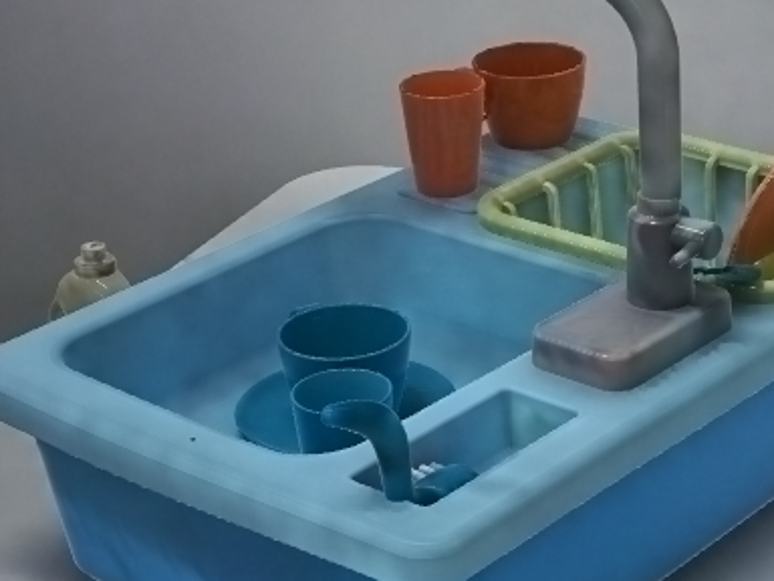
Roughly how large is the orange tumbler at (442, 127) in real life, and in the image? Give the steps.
Actual span ≈ 6.4 cm
Edges: (442, 70), (442, 197)
Apparent span = 197 - 70 = 127 px
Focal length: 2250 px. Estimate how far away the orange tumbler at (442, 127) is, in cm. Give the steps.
Distance from the camera = focal length * actual span / apparent span = 2250 * 6.4 / 127 = 113.4 cm
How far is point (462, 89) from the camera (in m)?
1.10
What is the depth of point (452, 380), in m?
1.03
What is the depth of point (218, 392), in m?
1.02
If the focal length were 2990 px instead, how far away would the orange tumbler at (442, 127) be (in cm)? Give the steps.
Distance from the camera = focal length * actual span / apparent span = 2990 * 6.4 / 127 = 150.7 cm
